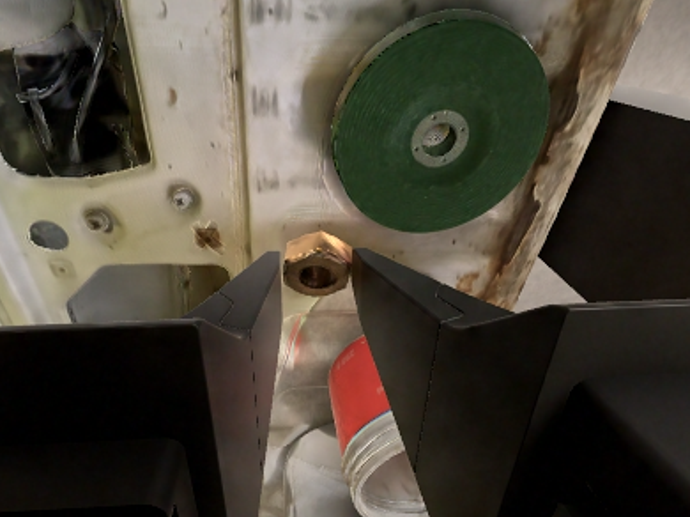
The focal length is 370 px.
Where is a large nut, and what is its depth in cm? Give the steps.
Position in the image: (308, 252)
Edges: (283, 263), (351, 263)
Apparent size = 351 - 283 = 68 px
Real size ≈ 1.9 cm
Depth = focal length · real size / apparent size = 370 · 1.9 / 68 = 10.3 cm
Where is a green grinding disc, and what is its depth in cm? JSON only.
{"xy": [390, 130], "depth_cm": 16.7}
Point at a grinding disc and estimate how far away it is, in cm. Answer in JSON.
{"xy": [379, 45], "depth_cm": 15.3}
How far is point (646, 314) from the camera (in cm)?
3.7
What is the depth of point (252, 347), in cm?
6.1
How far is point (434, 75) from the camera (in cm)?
15.6
